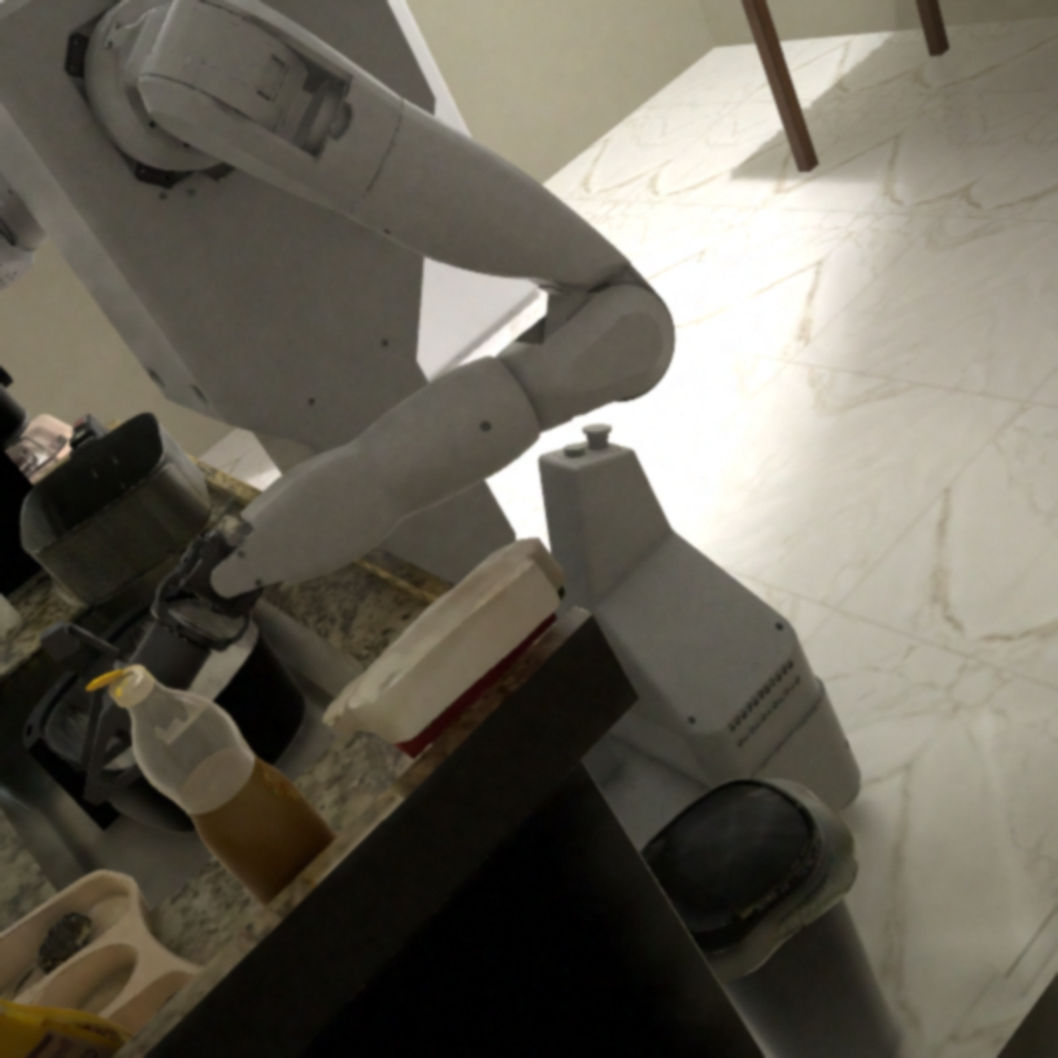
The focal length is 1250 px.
Prompt: how long the white folded cloth @ column 427, row 647 in real life
Response: 0.19 m

Prompt: How wide is the dark grey container @ column 119, row 485?
Response: 0.21 m

Prompt: Depth to the dark grey container @ column 119, row 485, please.
Response: 1.58 m

Prompt: Length of the straight line joining the white folded cloth @ column 427, row 647 and the dark grey container @ column 119, row 485?
Response: 0.86 m

Prompt: Tell me the distance from the viewpoint to the white folded cloth @ column 427, row 647.
Response: 0.85 m

